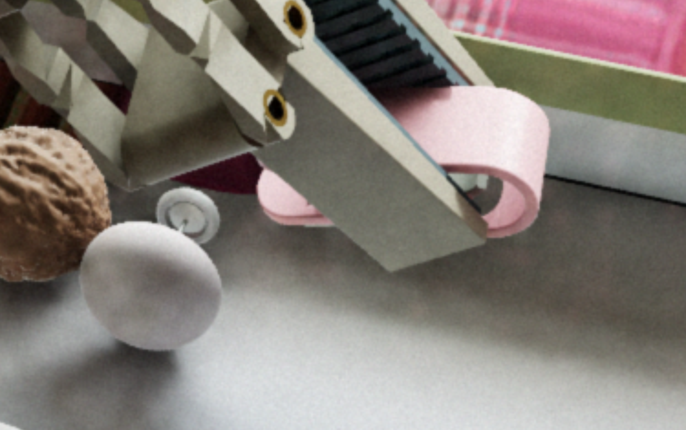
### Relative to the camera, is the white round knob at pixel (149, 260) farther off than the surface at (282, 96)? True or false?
True

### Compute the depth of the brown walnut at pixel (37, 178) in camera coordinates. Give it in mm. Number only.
500

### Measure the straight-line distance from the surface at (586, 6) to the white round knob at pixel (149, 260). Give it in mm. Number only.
118

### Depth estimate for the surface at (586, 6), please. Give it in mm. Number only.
558

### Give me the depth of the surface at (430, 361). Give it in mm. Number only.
507

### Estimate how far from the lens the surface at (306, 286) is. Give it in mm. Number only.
518

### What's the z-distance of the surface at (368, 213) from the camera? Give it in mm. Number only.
469

